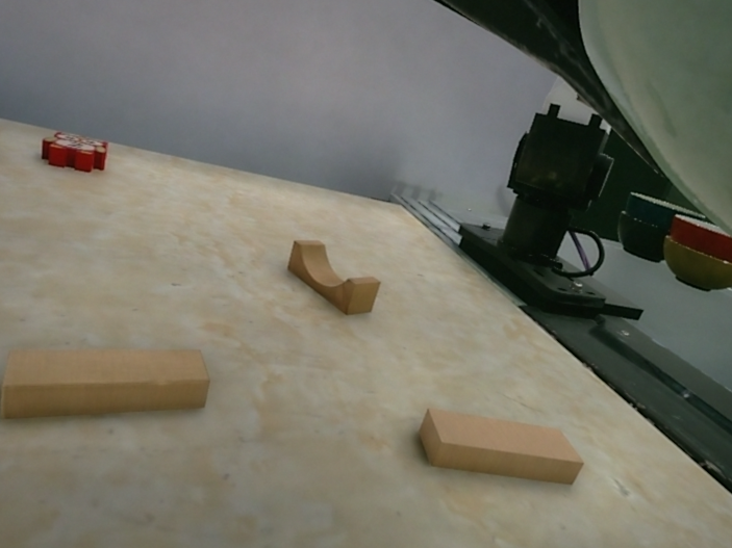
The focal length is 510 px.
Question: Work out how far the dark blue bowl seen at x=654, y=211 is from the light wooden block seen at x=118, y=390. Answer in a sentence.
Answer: The 3D distance between the dark blue bowl seen at x=654, y=211 and the light wooden block seen at x=118, y=390 comes to 34.0 in.

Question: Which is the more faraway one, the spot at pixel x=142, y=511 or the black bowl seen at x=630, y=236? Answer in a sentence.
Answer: Of the two, the spot at pixel x=142, y=511 and the black bowl seen at x=630, y=236, the farther is the black bowl seen at x=630, y=236.

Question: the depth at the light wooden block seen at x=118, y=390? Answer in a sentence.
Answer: The distance between the camera and the light wooden block seen at x=118, y=390 comes out to 8.2 in.

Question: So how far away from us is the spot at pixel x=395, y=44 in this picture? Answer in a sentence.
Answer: The scene depth at the spot at pixel x=395, y=44 is 29.0 in.

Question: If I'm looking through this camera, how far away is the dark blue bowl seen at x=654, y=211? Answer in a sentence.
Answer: Looking through the camera, the dark blue bowl seen at x=654, y=211 is about 33.1 in away.

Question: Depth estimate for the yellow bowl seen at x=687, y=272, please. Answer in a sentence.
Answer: From the look of it, the yellow bowl seen at x=687, y=272 is 29.7 in from the camera.

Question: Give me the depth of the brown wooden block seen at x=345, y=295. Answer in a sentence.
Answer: The scene depth at the brown wooden block seen at x=345, y=295 is 14.2 in.

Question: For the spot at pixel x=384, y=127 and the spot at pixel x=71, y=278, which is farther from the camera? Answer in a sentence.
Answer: Between the spot at pixel x=384, y=127 and the spot at pixel x=71, y=278, the one lying at greater depth is the spot at pixel x=384, y=127.

